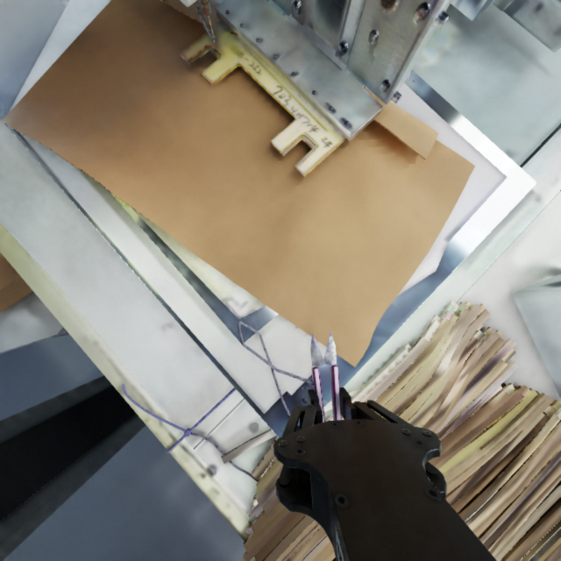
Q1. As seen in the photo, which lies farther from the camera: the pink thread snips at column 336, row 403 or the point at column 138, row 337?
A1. The point at column 138, row 337, it's more distant.

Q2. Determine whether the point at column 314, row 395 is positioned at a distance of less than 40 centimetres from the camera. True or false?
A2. True.

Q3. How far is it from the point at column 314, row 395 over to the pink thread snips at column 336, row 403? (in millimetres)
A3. 22 millimetres or so.

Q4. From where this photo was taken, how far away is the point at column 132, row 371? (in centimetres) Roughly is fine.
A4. About 24 centimetres.

